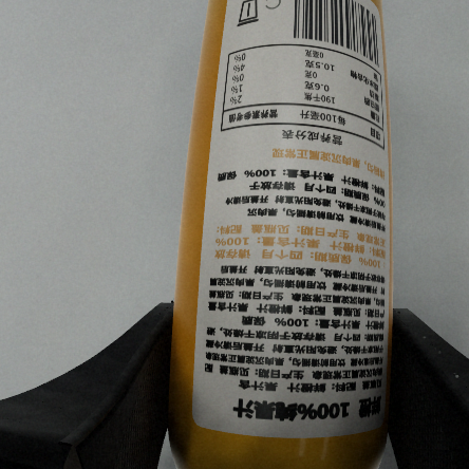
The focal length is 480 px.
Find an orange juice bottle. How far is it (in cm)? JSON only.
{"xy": [298, 378], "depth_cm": 8.6}
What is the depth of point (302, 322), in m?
0.088
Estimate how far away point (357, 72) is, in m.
0.106
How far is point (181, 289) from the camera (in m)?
0.103
